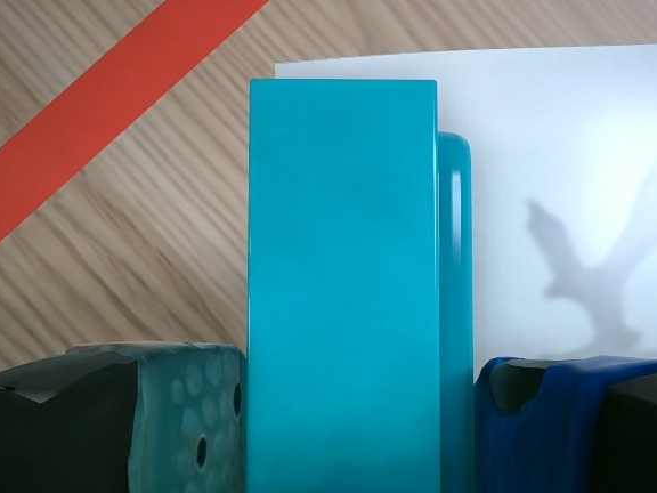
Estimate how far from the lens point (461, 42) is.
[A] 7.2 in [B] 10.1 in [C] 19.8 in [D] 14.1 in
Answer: B
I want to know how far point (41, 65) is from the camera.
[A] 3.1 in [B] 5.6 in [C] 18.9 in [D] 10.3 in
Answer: D
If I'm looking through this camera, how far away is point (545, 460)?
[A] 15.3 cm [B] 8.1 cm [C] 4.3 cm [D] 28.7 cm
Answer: B
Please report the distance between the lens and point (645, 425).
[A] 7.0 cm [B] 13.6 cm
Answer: A
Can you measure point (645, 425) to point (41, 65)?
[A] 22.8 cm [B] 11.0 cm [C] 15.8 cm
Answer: A
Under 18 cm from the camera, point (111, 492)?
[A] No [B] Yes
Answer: B
